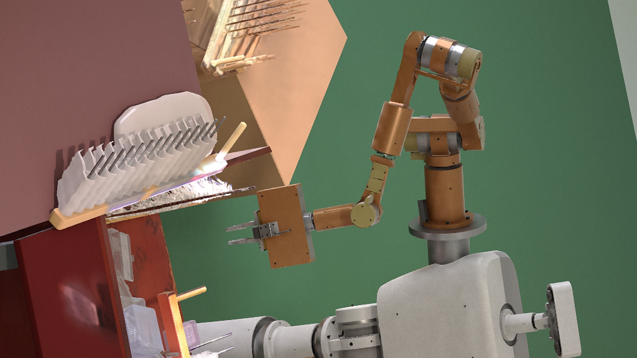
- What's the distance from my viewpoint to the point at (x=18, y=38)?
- 9.7 feet
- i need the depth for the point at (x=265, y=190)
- 11.9 feet
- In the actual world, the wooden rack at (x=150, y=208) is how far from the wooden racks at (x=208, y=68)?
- 3.5 feet
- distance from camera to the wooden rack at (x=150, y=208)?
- 11.4 feet
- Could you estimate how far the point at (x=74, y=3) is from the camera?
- 10.2 feet
